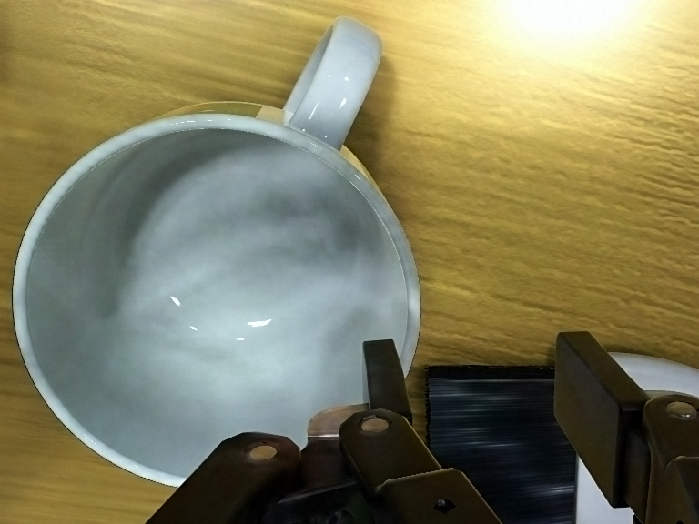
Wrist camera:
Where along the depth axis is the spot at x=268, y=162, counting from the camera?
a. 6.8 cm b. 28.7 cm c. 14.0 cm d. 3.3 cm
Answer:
b
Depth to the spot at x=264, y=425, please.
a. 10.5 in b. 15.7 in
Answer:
a
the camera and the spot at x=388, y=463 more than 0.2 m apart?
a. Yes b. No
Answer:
b
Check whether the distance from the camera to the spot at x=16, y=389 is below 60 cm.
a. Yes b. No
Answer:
a
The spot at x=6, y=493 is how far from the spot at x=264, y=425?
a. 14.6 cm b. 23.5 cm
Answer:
a
